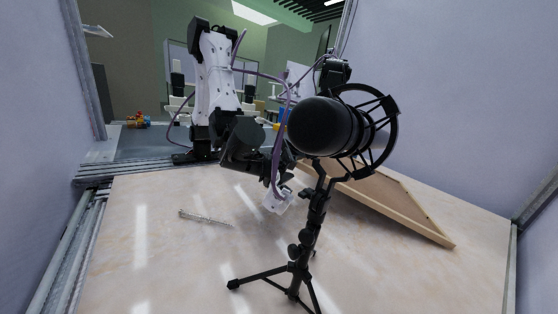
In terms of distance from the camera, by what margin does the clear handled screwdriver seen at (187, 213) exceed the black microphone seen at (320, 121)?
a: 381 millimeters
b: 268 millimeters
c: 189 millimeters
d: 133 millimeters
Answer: b: 268 millimeters
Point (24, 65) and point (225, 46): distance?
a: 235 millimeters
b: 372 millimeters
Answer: b: 372 millimeters
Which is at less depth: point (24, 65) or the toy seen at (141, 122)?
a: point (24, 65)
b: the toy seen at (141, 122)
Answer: a: point (24, 65)
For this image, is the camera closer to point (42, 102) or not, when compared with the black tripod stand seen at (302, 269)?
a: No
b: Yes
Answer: a: No
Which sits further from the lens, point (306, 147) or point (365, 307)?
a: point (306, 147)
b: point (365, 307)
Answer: b: point (365, 307)
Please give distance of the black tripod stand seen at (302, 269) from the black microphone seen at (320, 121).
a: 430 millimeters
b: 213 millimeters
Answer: b: 213 millimeters
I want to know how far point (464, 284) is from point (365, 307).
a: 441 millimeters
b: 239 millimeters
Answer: b: 239 millimeters
